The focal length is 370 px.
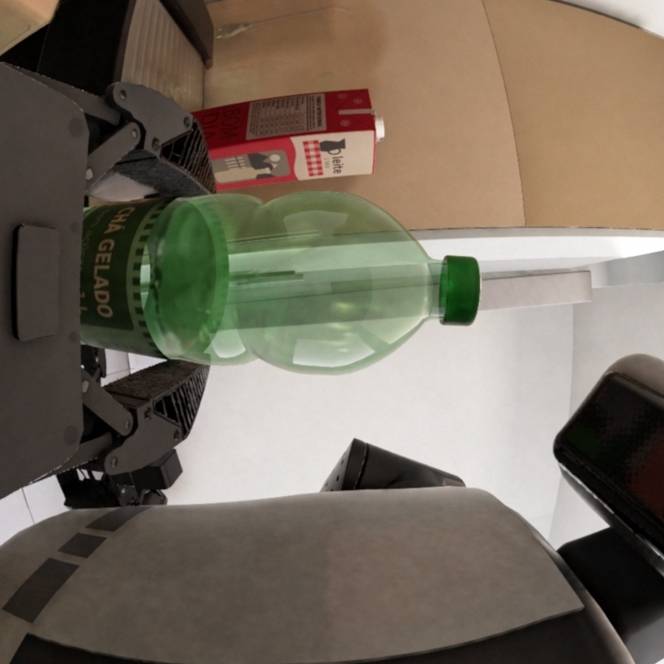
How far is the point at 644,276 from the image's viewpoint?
103.3cm

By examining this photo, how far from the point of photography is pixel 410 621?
0.335 ft

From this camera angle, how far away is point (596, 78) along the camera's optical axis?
406mm

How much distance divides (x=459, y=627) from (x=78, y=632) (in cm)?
14.4

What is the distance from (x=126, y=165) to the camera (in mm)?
112

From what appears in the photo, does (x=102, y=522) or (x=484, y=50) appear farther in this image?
(x=484, y=50)

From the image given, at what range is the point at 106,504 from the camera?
0.346 metres

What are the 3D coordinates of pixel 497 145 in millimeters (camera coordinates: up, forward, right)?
(261, 442, 236)

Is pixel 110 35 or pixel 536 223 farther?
pixel 536 223

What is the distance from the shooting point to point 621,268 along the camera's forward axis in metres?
1.035

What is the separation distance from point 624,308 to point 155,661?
1.919 meters

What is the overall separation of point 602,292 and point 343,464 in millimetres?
1816

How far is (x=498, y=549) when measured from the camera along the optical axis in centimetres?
13.9

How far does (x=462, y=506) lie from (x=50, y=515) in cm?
168.6

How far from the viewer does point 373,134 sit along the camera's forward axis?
31.6 centimetres

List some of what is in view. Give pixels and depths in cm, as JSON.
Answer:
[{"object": "green plastic bottle", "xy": [289, 315], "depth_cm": 12.5}, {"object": "red milk carton", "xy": [332, 138], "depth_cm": 31.8}]

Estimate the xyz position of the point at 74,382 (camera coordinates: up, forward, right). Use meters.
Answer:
(-0.012, 0.068, -0.057)

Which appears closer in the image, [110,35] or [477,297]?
[477,297]
